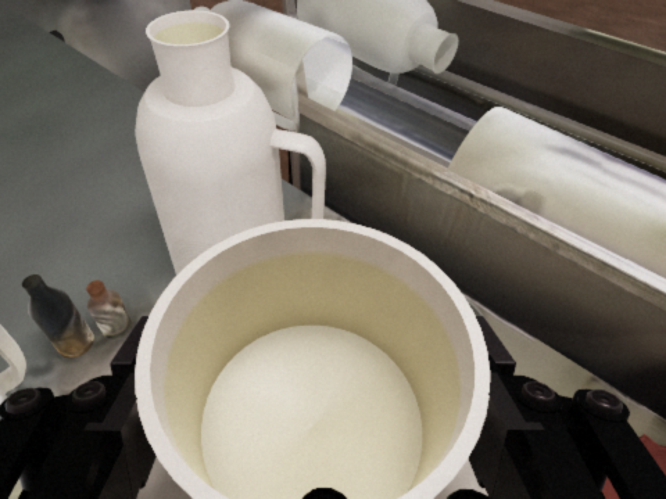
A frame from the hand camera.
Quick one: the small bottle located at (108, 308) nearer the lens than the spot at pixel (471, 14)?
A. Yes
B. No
A. Yes
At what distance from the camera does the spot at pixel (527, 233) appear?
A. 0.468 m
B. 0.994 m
A. 0.468 m
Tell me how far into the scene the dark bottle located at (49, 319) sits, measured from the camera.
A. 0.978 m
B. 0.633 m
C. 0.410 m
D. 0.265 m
C. 0.410 m
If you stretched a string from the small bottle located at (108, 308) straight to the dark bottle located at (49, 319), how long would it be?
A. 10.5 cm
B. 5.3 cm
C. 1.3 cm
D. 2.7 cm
B. 5.3 cm
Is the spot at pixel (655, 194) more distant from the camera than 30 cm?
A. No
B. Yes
B. Yes
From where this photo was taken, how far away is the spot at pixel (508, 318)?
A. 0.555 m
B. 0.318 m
A. 0.555 m
